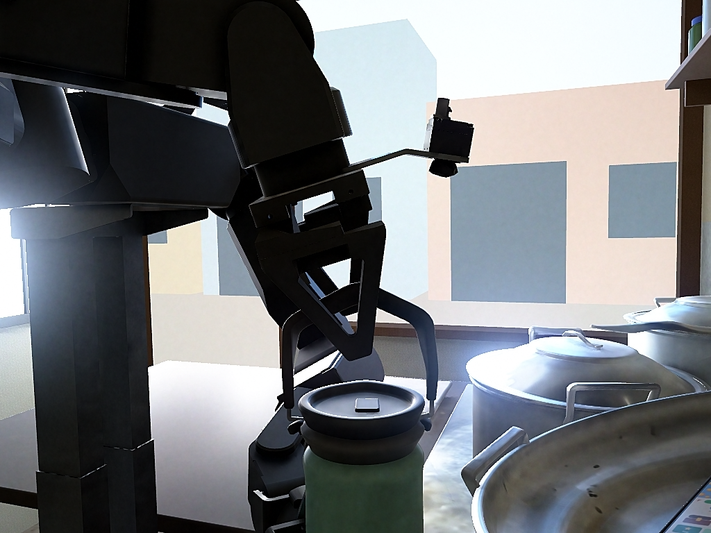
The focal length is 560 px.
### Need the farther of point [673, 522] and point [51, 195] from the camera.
point [51, 195]

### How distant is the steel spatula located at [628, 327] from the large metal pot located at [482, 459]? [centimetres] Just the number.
34.0

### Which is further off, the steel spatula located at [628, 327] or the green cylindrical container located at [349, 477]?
steel spatula

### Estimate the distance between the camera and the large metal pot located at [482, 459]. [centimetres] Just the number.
42.0

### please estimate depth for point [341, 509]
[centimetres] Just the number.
35.8

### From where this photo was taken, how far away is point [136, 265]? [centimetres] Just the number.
81.0

